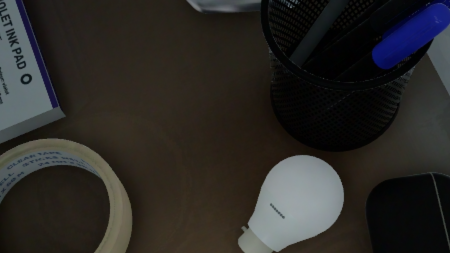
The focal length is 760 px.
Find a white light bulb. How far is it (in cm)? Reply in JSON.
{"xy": [298, 199], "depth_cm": 39.8}
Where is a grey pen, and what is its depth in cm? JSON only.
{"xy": [330, 17], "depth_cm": 41.7}
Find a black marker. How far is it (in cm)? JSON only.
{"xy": [339, 52], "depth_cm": 40.7}
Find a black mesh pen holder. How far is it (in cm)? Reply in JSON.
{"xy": [367, 118], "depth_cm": 41.0}
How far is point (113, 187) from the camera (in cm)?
42.8
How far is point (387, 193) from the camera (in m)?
0.420
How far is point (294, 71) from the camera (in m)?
0.367
